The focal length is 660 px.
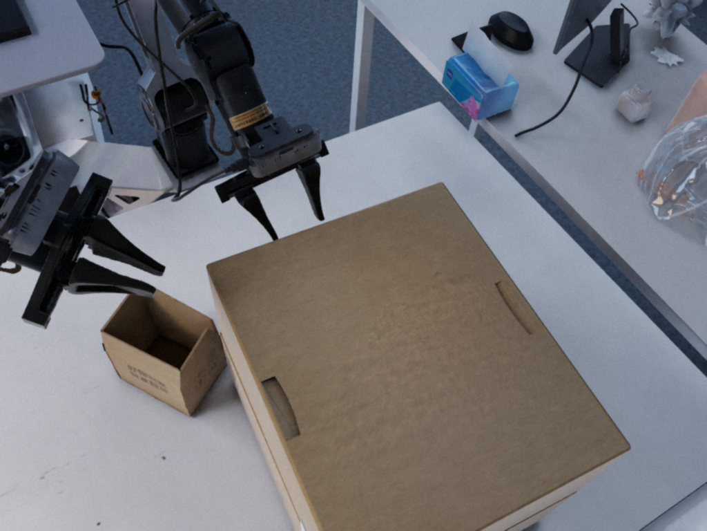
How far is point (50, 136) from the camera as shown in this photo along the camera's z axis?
1239 mm

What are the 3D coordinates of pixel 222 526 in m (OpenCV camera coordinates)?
(-0.159, 0.316, 0.799)

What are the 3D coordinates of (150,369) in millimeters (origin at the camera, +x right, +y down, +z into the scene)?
(-245, 126, 798)

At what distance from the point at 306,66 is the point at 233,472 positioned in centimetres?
179.8

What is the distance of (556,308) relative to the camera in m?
0.993

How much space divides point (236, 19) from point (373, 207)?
2.004 m

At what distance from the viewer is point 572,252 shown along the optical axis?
1.053 meters

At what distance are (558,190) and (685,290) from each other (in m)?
0.255

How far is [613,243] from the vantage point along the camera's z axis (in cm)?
106.7

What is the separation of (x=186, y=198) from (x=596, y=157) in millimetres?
715

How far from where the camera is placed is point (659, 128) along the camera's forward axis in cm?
122.0

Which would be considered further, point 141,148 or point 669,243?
point 141,148

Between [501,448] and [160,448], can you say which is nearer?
[501,448]

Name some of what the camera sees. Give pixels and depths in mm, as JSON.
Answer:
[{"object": "brown cardboard box", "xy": [424, 391], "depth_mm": 605}, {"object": "tissue pack", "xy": [477, 84], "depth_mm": 1167}, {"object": "mouse", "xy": [507, 24], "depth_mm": 1310}, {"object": "small jar", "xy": [637, 106], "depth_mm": 1193}]

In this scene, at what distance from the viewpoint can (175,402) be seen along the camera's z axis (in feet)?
2.799

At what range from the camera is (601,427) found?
0.595m

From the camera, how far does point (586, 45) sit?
1331 mm

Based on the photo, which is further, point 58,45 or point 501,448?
point 58,45
